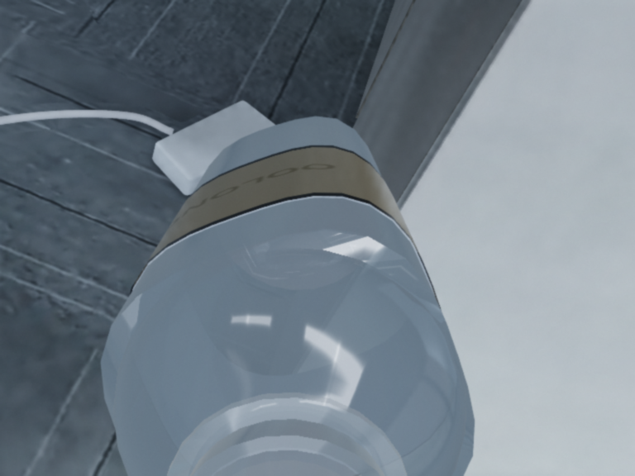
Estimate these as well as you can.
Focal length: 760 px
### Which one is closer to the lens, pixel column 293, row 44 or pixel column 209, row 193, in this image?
Pixel column 209, row 193

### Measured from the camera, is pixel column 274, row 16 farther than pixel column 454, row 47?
Yes

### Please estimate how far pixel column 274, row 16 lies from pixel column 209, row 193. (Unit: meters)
Approximately 1.3 m

